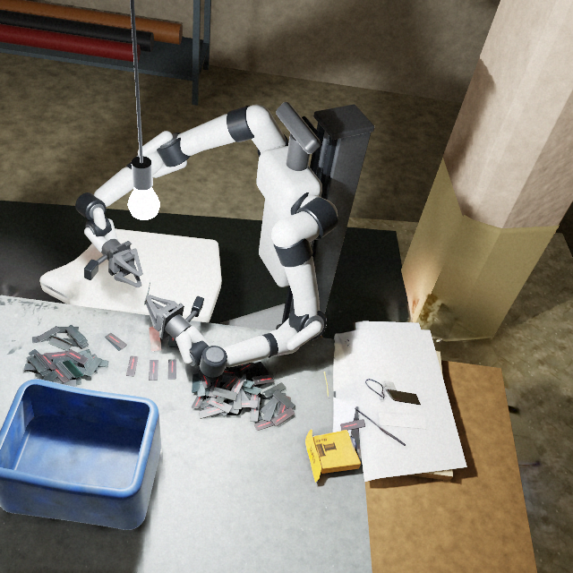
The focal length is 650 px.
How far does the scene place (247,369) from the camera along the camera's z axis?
5.798ft

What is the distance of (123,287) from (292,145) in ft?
2.508

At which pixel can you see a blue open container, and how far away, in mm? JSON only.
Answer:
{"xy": [48, 433], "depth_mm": 1575}

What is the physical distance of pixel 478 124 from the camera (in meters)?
2.249

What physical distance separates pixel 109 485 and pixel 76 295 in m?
0.721

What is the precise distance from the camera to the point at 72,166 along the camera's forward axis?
3.332 m

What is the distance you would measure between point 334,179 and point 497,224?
0.827 metres

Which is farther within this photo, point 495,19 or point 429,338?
point 495,19

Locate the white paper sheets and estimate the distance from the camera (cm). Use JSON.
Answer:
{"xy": [385, 354], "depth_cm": 185.2}

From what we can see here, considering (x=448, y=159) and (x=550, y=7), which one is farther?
(x=448, y=159)

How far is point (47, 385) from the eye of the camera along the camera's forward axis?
147.7 cm

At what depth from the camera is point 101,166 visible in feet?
11.008

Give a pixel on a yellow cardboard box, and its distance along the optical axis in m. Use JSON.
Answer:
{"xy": [338, 445], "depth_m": 1.640}

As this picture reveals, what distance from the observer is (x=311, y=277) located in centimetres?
167.6

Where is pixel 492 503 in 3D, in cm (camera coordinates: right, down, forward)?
(51.6, 54.3, 162.0)

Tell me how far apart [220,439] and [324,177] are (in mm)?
746

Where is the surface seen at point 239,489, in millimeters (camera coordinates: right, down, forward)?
(-113, 489, 1564)

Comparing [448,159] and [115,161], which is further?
[115,161]

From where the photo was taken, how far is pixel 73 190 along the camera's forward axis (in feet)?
10.547

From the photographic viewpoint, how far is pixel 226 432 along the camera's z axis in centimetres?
165.9
